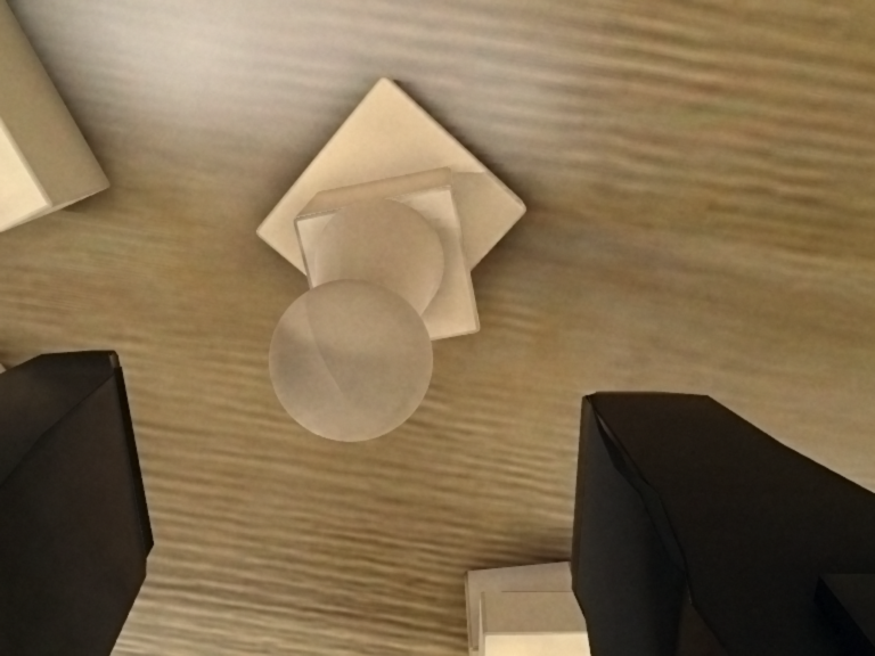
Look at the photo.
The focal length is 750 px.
Relative to the gripper, is the spot at pixel <196, 366> on the left?
Yes
After a 5 centimeters push forward along its pointing axis, is the end effector still shy of the spot at pixel <196, 366>?
Yes
Measure the gap from the fingertips to the spot at pixel <193, 33>. Answer in centimetres. No need to be exact.
13 centimeters
What lateral and vertical jog brings the TCP onto the line toward the spot at pixel <98, 60>, in centimetres? No need to be exact.
7 centimeters to the left; 4 centimeters up
Quick check: fingertips to the spot at pixel <98, 60>, along the approach axis, how far, in centimetres? No need to be exact.
11 centimeters
